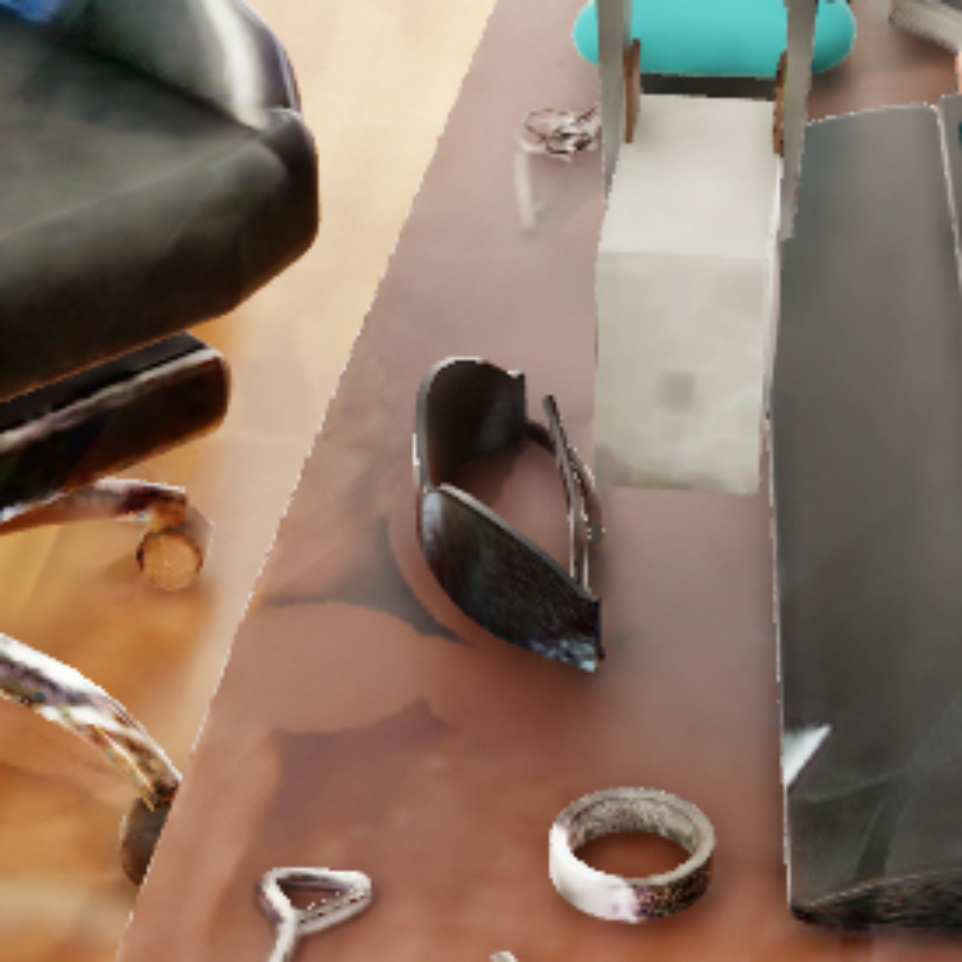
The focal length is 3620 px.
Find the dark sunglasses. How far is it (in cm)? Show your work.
Pixel: (491, 411)
Opposite edges: (416, 514), (600, 514)
Apparent size = 600 - 416 = 184 px
True size ~ 6.0 cm
Distance from the camera = focal length * true size / apparent size = 3620 * 6.0 / 184 = 118.0 cm
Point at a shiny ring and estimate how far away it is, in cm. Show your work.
Pixel: (606, 897)
Opposite edges: (550, 853), (712, 853)
Apparent size = 712 - 550 = 162 px
True size ~ 4.4 cm
Distance from the camera = focal length * true size / apparent size = 3620 * 4.4 / 162 = 98.3 cm
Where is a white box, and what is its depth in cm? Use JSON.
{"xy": [708, 239], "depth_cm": 99.2}
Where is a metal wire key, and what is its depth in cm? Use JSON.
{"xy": [351, 876], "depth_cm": 97.9}
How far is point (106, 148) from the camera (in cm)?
194.1
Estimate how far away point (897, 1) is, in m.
1.46
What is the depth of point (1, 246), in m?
1.85
